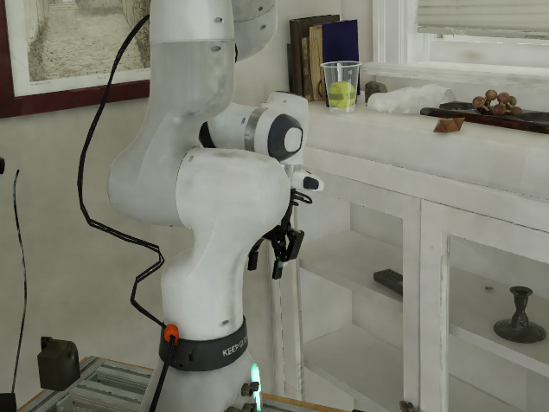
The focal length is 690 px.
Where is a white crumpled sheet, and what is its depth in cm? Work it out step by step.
Location: (416, 99)
Endpoints: (367, 105), (454, 94)
Span in pixels = sqrt((454 - 367)^2 + (105 - 94)^2) = 88 px
Actual span ≈ 19.2 cm
Distance = focal length * actual span / span in pixels = 690 * 19.2 / 88 = 150.5 cm
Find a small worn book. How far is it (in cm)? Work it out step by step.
Location: (306, 82)
Endpoints: (304, 37), (310, 102)
Span in pixels = sqrt((310 - 304)^2 + (102 - 37)^2) = 65 px
Actual span ≈ 16.6 cm
Distance = focal length * actual span / span in pixels = 690 * 16.6 / 65 = 176.2 cm
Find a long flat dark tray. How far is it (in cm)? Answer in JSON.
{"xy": [532, 119], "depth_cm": 134.7}
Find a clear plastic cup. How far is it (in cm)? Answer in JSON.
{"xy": [339, 82], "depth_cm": 157.4}
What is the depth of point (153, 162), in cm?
88.0
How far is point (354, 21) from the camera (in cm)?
177.7
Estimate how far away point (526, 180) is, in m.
1.188
